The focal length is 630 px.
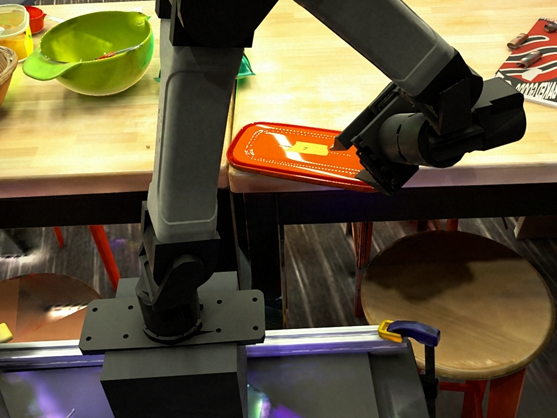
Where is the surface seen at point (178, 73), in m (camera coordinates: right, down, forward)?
(-0.077, -0.104, 0.487)

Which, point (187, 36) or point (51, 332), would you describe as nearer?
point (187, 36)

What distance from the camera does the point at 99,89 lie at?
39.99 inches

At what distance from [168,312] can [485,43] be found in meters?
0.807

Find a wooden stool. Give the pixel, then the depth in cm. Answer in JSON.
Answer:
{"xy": [431, 267], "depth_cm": 115.5}

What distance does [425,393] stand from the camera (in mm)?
874

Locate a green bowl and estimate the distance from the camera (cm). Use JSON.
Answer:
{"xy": [68, 43], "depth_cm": 110.2}

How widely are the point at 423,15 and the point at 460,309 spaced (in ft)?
1.887

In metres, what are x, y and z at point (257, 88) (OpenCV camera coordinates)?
(-0.036, -0.203, 1.064)

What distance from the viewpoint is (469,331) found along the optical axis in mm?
1047

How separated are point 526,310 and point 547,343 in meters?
0.065

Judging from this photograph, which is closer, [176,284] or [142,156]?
[176,284]

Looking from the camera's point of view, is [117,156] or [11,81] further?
[11,81]

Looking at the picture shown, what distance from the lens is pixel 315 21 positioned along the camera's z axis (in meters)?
1.245

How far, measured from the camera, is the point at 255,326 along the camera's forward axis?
68.8cm

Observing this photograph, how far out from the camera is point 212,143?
1.780ft

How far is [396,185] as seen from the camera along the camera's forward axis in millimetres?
754

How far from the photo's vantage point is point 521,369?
1.051 m

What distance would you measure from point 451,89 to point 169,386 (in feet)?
1.342
